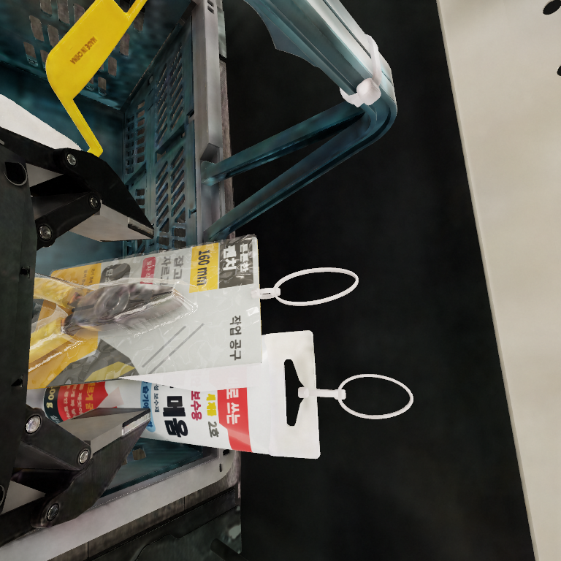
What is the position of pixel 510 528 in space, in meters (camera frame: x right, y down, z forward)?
(0.128, 0.137, 0.171)

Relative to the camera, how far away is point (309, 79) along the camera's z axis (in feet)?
1.006

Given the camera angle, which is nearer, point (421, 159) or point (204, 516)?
point (421, 159)

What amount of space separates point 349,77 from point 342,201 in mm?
185

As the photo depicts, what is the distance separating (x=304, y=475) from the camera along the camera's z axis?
274 millimetres

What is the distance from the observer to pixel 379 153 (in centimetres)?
24.9

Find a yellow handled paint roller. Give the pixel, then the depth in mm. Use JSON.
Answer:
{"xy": [93, 43], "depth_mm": 188}

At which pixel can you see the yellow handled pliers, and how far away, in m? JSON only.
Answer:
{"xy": [172, 336], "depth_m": 0.152}

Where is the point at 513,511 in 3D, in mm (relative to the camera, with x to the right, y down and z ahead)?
(129, 128, 171)

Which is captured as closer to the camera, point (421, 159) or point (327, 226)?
point (421, 159)

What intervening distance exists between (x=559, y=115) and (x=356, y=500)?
26.6 centimetres

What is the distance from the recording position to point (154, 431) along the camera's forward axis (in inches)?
5.96

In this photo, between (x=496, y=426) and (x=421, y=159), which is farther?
(x=421, y=159)

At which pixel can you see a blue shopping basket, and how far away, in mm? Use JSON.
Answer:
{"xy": [367, 118], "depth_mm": 107}

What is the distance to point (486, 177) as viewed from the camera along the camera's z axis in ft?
0.468

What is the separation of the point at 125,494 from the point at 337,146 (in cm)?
16.2

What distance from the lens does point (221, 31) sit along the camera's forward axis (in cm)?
41.4

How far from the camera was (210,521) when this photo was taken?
0.296 metres

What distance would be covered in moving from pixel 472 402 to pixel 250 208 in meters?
0.177

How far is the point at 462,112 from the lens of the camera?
151 mm
